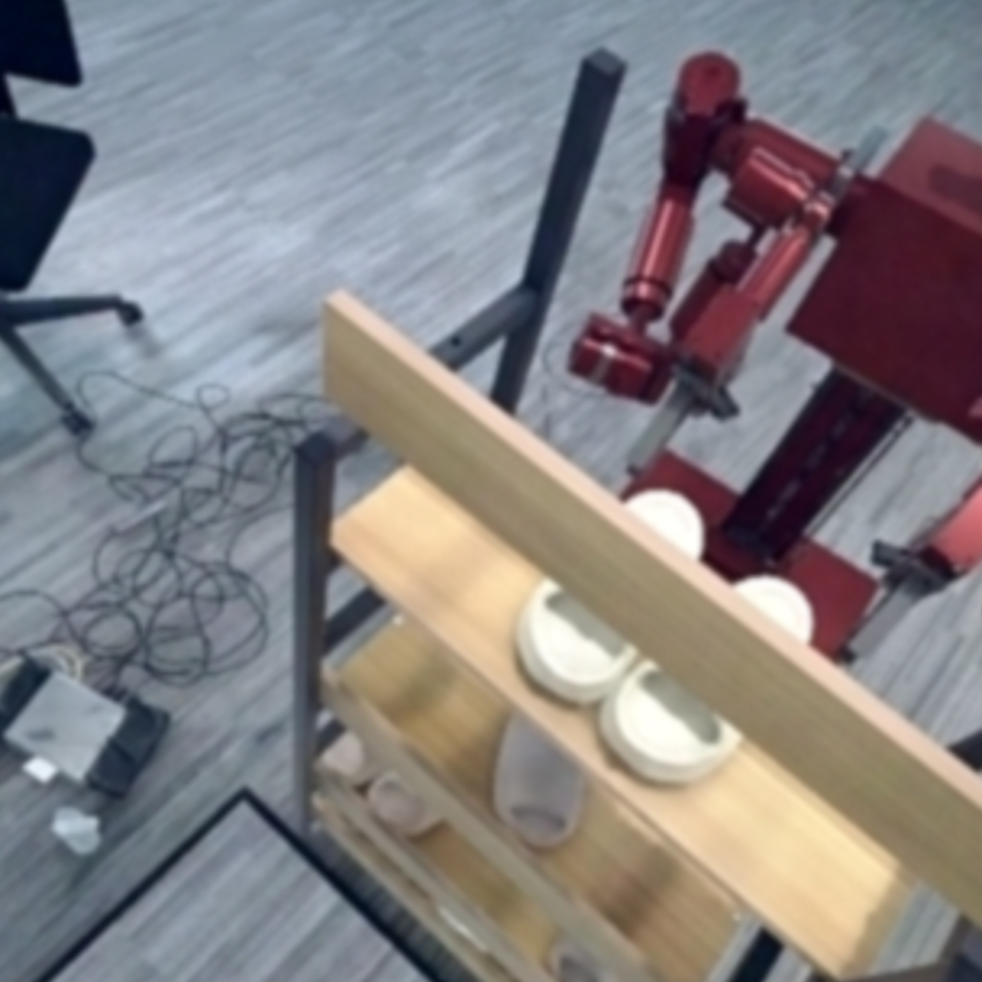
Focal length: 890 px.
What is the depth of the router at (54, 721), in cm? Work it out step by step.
True span ≈ 19.4 cm
Opposite edges: (35, 776), (70, 678)
Span in pixels = √((70 - 35)² + (776 - 678)²) = 104 px
Distance = focal length · true span / span in pixels = 890 · 19.4 / 104 = 166.0 cm
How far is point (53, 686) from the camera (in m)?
1.743
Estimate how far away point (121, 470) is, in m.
2.067
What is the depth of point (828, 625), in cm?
183.5
